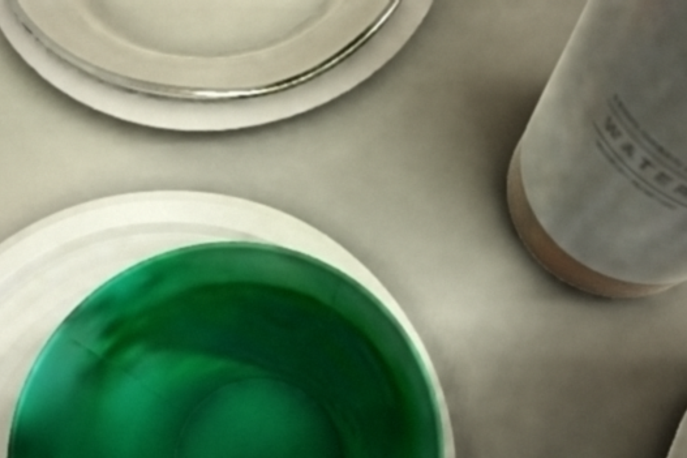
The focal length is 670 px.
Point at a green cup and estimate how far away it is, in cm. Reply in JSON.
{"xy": [200, 381], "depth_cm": 19.1}
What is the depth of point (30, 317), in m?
0.226
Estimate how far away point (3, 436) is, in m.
0.218
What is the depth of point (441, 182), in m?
0.242
